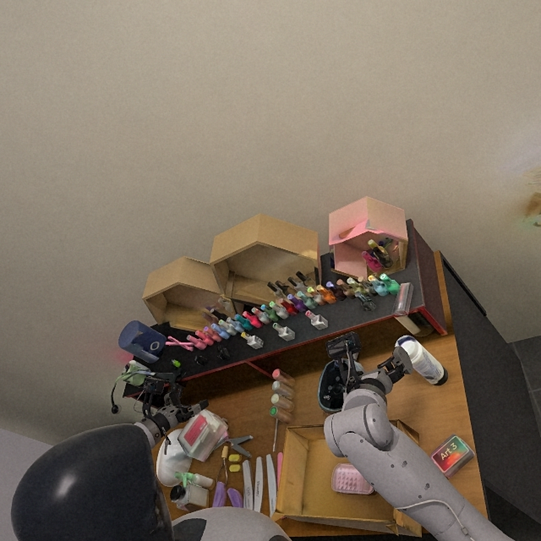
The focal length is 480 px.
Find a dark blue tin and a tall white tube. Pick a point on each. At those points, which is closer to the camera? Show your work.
Dark blue tin: pixel (140, 336), depth ≈ 172.9 cm
Tall white tube: pixel (425, 369), depth ≈ 116.5 cm
Depths: 116.5 < 172.9
Closer to the camera: tall white tube
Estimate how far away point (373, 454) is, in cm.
79.3
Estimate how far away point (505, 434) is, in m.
1.391
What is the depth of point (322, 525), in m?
1.232
